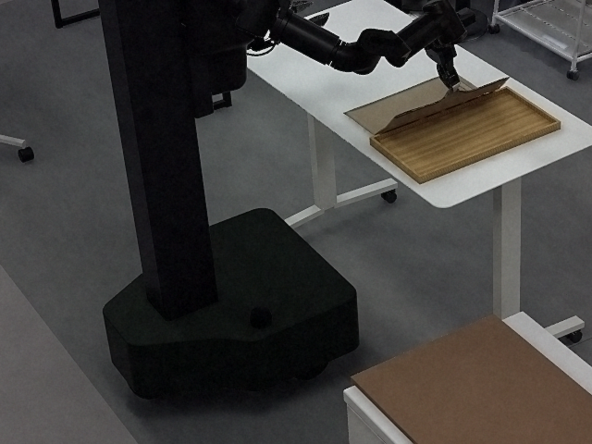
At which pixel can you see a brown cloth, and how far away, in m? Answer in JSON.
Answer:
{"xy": [380, 117], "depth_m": 4.546}

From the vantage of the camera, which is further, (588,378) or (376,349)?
(376,349)

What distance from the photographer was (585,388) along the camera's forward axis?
13.109ft

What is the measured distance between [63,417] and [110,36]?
128.7 cm

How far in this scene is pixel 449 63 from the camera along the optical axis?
4267 mm

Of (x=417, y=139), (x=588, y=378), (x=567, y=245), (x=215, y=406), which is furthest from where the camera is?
(x=567, y=245)

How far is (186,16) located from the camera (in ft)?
13.314

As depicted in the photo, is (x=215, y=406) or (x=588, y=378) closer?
(x=588, y=378)

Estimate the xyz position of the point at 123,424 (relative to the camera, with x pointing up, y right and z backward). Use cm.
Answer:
(-61.8, -52.7, -468.3)

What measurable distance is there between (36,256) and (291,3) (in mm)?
1869

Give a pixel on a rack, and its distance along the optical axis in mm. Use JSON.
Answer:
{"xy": [576, 35], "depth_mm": 6160}

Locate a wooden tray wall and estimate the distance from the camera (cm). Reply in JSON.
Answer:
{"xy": [477, 101], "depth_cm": 455.8}

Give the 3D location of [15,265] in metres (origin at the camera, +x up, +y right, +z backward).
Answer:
(-0.155, -0.993, -5.423)

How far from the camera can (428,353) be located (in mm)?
4127

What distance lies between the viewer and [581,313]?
4.983m

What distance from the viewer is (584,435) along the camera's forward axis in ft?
12.537

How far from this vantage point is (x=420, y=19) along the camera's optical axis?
4.076 m

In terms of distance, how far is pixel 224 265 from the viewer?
4769 millimetres

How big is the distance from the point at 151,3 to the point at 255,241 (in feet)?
3.585

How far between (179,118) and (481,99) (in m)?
0.938
